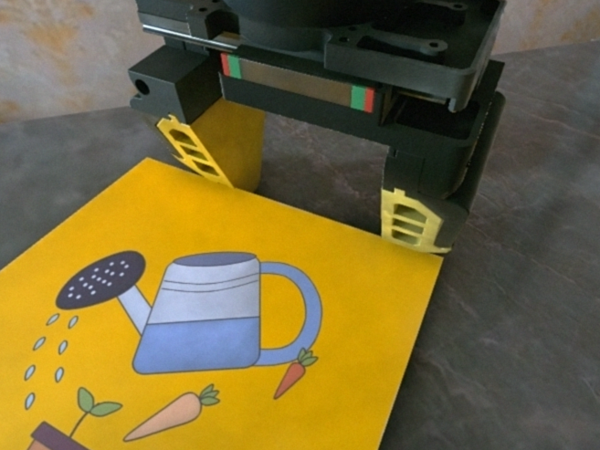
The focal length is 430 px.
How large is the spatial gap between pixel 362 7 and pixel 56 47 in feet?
0.93

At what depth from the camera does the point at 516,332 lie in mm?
157

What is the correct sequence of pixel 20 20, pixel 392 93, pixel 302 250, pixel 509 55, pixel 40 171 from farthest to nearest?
pixel 509 55 → pixel 20 20 → pixel 40 171 → pixel 302 250 → pixel 392 93

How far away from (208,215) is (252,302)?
4.9 cm

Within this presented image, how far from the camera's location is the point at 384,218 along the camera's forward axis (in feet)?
0.49

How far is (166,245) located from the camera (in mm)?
167

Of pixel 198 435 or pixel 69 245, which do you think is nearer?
pixel 198 435

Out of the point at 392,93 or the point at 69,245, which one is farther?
the point at 69,245

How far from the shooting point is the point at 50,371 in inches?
5.12

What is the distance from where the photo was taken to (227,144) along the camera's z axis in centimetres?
17.5

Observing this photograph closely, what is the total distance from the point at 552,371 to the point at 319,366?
8.2 cm

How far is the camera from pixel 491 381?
0.470 ft

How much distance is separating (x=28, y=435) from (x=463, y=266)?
0.519 feet

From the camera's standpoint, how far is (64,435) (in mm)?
117

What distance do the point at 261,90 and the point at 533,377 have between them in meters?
0.13

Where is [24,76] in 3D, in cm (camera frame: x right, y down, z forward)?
(-19.8, -10.7, 31.0)

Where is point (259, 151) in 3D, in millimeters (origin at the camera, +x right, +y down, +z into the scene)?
(-19, -34, 201)

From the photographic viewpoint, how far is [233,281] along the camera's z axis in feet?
0.51

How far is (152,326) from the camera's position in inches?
5.56

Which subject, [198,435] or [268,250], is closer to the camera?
[198,435]

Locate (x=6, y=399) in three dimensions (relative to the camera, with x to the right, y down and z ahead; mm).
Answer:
(-84, 50, 124)

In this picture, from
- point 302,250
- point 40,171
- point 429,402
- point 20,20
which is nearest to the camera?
point 429,402

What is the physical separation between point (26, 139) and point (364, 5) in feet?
0.71
